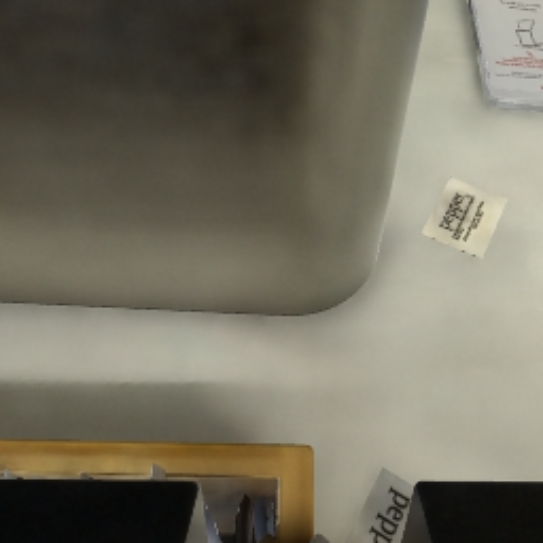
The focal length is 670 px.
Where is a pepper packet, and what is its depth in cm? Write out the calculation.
Position in the image: (461, 217)
Endpoints: (437, 204), (494, 228)
Apparent span = √((494 - 437)² + (228 - 204)²) = 62 px
Real span ≈ 2.6 cm
Depth = focal length · real span / apparent span = 670 · 2.6 / 62 = 28.1 cm
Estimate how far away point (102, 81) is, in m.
0.163
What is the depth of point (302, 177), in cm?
18.8
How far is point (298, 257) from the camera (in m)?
0.219
